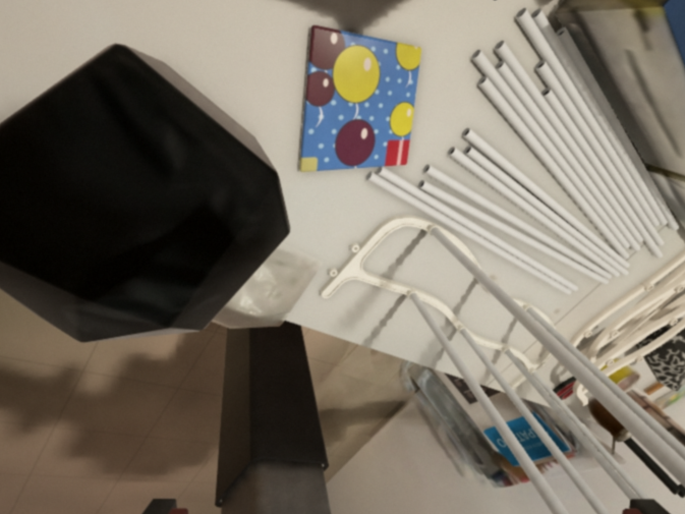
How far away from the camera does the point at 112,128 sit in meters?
0.174

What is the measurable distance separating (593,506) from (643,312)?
0.537 metres

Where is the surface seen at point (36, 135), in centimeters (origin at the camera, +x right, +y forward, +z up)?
(-15.5, 16.7, 6.2)

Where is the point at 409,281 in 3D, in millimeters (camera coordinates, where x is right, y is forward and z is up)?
(105, 503, -37)

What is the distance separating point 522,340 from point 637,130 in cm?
42.3

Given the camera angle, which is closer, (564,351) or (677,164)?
(564,351)

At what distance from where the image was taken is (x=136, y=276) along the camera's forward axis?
20.0cm

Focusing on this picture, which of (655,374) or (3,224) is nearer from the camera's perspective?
(3,224)

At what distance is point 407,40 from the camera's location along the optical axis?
0.325 m

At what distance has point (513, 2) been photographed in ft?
1.080

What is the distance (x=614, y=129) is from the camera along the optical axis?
0.436 metres

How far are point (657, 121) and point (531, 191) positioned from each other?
0.151 metres

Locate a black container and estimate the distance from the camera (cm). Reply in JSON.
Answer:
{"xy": [139, 224], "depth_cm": 18.7}

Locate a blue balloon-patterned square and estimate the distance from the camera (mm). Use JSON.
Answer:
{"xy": [373, 108], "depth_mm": 343}

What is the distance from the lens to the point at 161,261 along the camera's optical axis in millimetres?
201

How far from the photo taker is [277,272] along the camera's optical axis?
425 millimetres

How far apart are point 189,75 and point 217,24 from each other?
5.0 centimetres

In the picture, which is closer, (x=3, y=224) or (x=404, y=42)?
(x=3, y=224)

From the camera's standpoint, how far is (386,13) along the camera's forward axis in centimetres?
30.8
